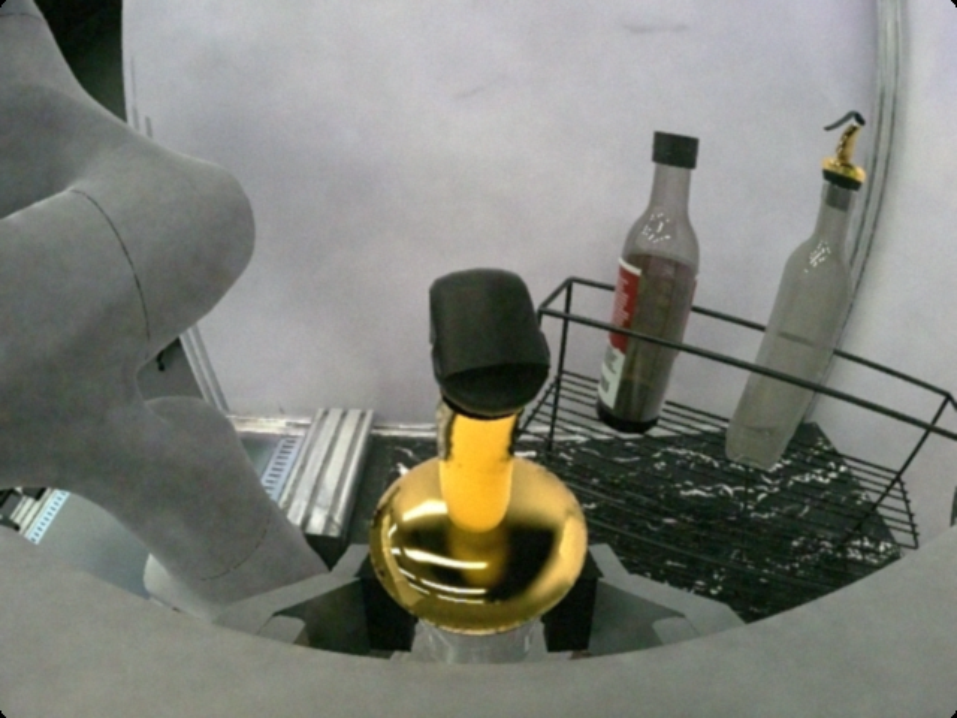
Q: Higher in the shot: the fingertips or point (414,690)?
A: The fingertips
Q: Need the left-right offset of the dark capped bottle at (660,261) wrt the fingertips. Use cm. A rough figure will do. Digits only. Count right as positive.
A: 12
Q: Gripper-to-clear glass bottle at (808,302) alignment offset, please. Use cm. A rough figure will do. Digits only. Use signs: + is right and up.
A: [23, 9]
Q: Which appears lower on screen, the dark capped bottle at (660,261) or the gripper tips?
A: The gripper tips
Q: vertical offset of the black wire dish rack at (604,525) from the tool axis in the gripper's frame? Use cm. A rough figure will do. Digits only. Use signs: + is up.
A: -6
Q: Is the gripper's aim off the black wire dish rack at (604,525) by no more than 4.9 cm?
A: No
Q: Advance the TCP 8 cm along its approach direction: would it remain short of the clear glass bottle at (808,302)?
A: Yes
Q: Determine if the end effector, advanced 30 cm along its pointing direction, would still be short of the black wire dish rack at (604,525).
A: No
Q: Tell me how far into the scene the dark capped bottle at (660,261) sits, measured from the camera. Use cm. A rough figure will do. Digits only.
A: 26
